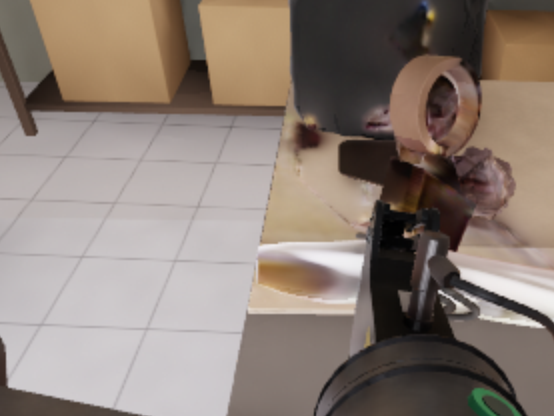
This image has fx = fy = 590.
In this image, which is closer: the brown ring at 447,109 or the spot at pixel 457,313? the spot at pixel 457,313
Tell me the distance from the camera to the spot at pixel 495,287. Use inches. ~10.2 inches
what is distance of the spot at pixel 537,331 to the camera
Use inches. ~21.1 inches
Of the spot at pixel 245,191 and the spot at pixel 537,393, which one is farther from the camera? the spot at pixel 245,191
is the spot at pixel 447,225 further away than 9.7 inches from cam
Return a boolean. true
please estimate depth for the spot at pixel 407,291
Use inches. ~7.9 inches
